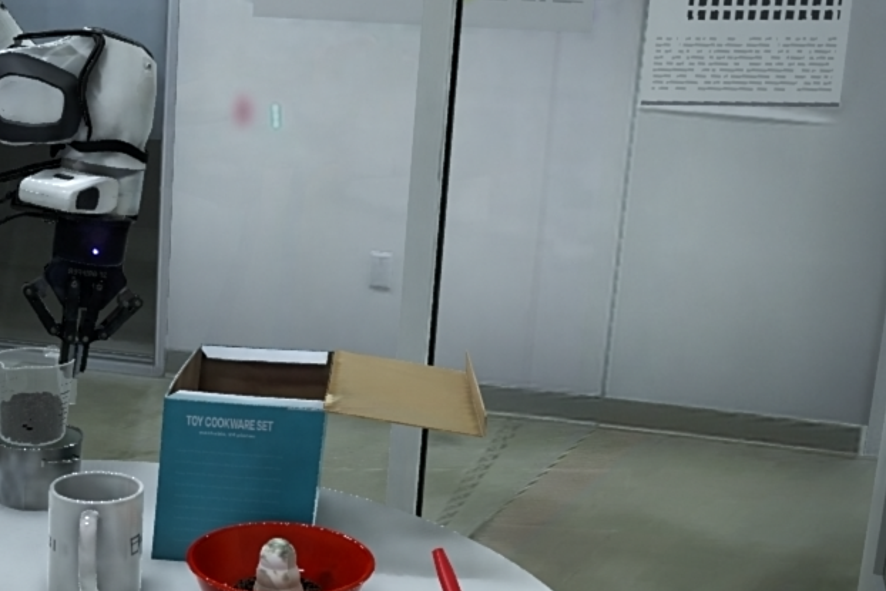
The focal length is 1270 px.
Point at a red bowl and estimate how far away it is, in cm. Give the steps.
Pixel: (348, 566)
Edges: (196, 581), (365, 581)
Span in the image = 365 − 196 = 169 px
True span ≈ 13.9 cm
Depth = focal length × true span ÷ span in the image = 1270 × 13.9 ÷ 169 = 104.5 cm
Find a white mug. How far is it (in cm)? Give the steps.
Pixel: (113, 564)
Edges: (48, 538), (142, 540)
Span in the image = √((142 − 48)² + (540 − 538)²) = 94 px
True span ≈ 8.0 cm
Depth = focal length × true span ÷ span in the image = 1270 × 8.0 ÷ 94 = 108.1 cm
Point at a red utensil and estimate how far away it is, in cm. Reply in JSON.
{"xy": [449, 587], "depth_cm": 99.5}
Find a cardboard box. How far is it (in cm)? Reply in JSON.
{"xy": [222, 460], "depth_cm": 118.1}
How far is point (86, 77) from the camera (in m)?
1.222
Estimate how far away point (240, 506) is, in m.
1.189
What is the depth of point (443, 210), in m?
2.537
